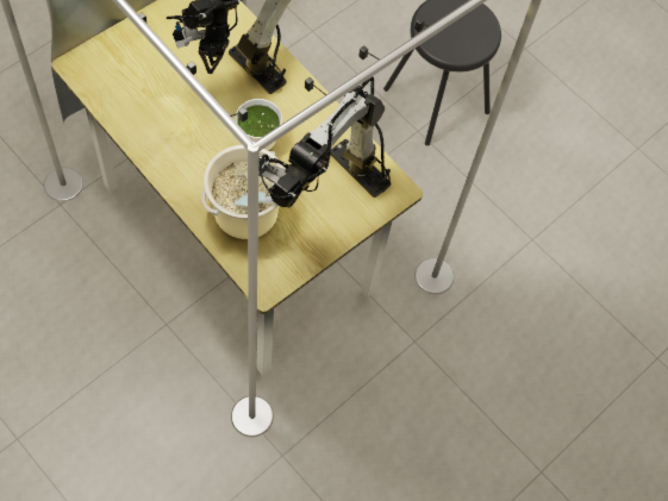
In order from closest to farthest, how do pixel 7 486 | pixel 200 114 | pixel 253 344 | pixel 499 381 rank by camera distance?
pixel 253 344 → pixel 200 114 → pixel 7 486 → pixel 499 381

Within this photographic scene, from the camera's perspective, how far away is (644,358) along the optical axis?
3.765 m

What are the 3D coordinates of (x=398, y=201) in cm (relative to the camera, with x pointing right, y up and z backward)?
(18.5, 14.1, -312.2)

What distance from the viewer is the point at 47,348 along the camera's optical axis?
143.16 inches

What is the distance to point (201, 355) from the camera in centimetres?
366.2

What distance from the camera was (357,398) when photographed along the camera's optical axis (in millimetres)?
3635

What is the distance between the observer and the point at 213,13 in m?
2.857

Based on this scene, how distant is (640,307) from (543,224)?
1.484 ft

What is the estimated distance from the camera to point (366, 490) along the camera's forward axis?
3.505m

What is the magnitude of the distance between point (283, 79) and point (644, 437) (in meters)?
1.695

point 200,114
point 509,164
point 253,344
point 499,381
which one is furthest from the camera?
point 509,164

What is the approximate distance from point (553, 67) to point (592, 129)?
1.014ft

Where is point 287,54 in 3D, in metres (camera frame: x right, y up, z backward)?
(-0.142, 0.602, -3.316)

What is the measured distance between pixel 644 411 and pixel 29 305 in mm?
2116

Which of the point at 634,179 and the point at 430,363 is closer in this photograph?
the point at 430,363

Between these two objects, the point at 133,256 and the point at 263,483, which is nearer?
the point at 263,483

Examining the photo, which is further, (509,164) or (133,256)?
(509,164)

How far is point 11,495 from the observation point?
342.4 cm

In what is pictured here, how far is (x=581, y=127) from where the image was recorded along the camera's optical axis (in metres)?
4.157

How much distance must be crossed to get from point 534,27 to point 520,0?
14.2 cm

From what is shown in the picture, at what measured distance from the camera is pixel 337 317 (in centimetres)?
375.4

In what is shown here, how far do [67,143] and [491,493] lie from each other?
1.945m

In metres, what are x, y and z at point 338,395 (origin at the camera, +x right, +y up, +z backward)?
(0.016, -0.484, -3.634)
